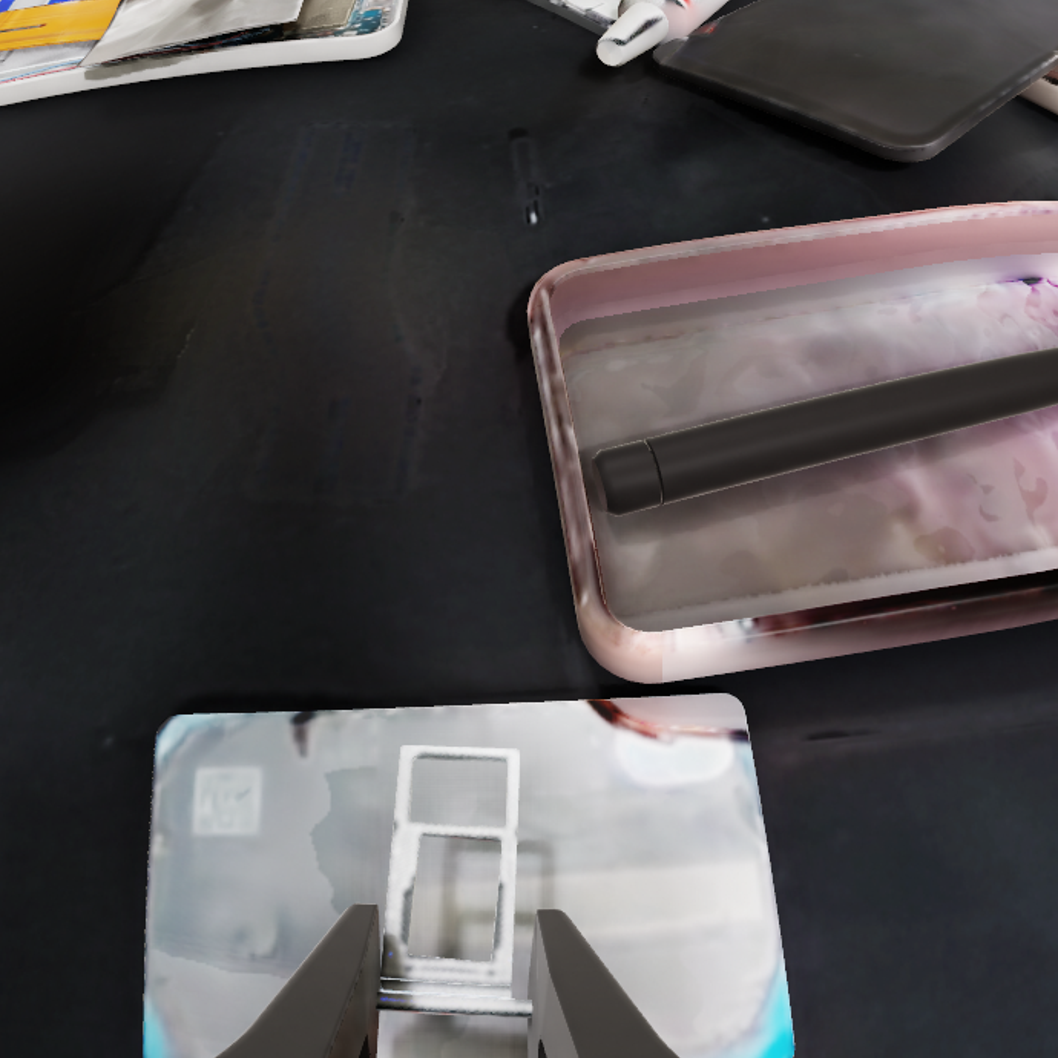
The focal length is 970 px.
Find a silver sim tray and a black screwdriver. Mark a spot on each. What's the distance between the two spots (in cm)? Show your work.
Silver sim tray: pixel (451, 982), depth ≈ 10.5 cm
Black screwdriver: pixel (865, 423), depth ≈ 14.3 cm
Gap across the image ≈ 9.7 cm
Depth gap = 14.3 - 10.5 = 3.8 cm
Total distance = √(gap across the image² + depth gap²) = √(9.7² + 3.8²) = 10.4 cm
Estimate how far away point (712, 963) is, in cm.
12.3
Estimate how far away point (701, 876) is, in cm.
12.8
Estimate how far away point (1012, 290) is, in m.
0.16
